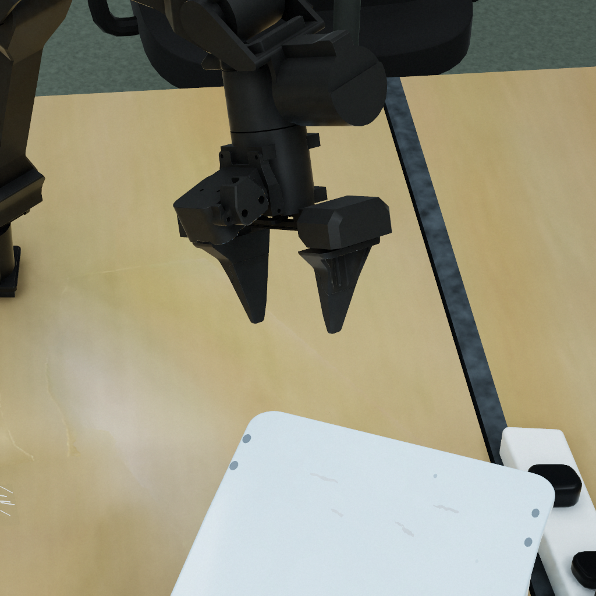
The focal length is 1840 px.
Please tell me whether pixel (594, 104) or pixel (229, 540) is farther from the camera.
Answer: Of pixel (594, 104) and pixel (229, 540), the camera is farther from pixel (594, 104).
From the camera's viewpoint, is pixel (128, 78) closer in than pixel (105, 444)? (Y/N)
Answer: N
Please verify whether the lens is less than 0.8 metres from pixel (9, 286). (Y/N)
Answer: N
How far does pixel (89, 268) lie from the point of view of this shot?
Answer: The distance between the camera and pixel (89, 268) comes out to 1.82 metres.
